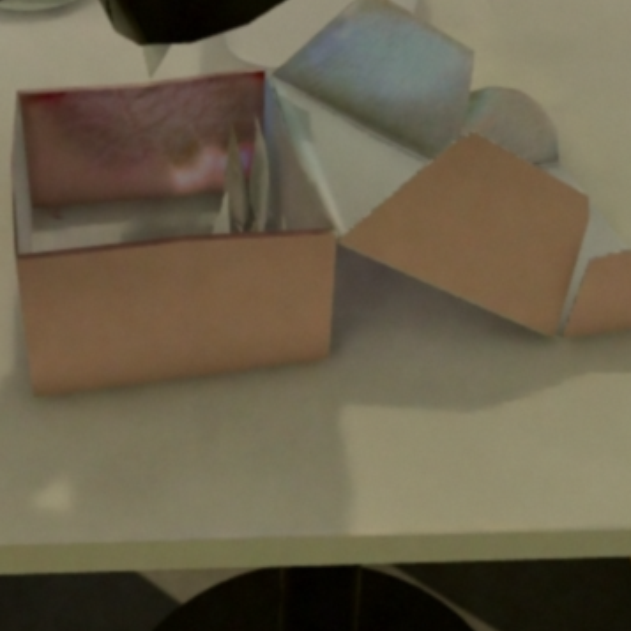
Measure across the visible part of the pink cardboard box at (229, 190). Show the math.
Real size ≈ 35.0 cm
Edge pixels: (12, 215), (558, 154)
Size in the image = √((558 - 12)² + (215 - 154)²) = 549 px
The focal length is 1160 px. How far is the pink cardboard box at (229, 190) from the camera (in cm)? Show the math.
Depth = focal length · real size / size in the image = 1160 · 35.0 / 549 = 74.0 cm
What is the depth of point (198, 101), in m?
0.685
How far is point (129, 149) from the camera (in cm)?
68.8
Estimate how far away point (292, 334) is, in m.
0.579
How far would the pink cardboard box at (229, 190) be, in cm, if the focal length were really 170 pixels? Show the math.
Depth = focal length · real size / size in the image = 170 · 35.0 / 549 = 10.8 cm
